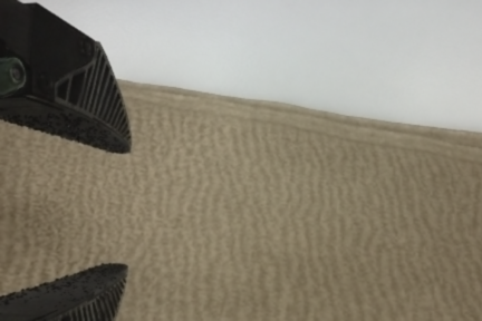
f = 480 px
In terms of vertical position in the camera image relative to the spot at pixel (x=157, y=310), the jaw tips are further up.
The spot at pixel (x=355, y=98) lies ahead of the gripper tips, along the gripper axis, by 5.9 inches.
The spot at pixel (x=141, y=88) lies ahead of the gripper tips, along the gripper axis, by 4.8 inches.
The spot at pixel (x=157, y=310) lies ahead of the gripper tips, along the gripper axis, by 2.3 inches.
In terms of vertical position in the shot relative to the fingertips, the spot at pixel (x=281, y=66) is further up.
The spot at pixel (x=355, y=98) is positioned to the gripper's right.
